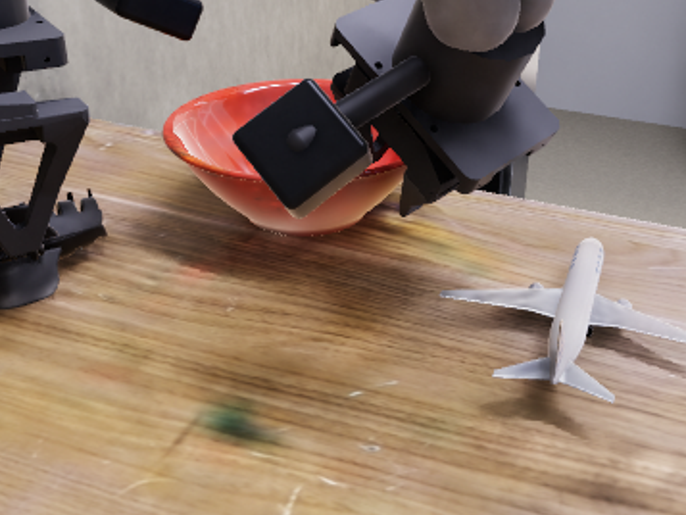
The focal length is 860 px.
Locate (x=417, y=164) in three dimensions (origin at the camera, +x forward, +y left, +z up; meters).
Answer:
(0.394, -0.035, 0.043)

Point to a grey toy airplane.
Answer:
(571, 335)

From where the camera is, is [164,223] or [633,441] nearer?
[633,441]

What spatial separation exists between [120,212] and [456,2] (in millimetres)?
292

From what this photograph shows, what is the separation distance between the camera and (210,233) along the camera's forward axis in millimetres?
519

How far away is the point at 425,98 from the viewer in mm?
375

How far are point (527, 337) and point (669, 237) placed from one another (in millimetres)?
148

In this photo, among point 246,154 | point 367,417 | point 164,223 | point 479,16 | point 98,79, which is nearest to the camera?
point 479,16

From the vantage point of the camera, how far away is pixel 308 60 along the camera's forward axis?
2089 millimetres

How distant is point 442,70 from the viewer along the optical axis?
356 millimetres

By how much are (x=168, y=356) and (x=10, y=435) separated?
7.4cm

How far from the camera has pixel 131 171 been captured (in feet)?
1.954

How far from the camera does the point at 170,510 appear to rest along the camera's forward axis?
333mm

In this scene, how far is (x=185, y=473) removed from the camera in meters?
0.349

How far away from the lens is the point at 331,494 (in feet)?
1.103

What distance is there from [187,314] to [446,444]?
0.516 ft

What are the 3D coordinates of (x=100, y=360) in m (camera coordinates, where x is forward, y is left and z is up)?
(0.413, 0.111, -0.047)

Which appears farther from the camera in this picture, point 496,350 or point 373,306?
point 373,306
